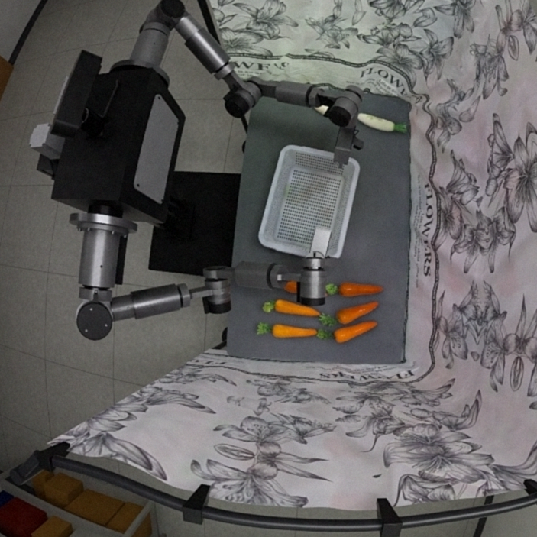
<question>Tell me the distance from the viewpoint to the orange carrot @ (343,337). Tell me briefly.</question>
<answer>The camera is 108.1 centimeters from the orange carrot @ (343,337).</answer>
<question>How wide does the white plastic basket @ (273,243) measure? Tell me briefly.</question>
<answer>25.5 centimeters wide.</answer>
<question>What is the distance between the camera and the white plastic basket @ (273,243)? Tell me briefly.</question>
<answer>Estimated at 103.3 centimeters.</answer>
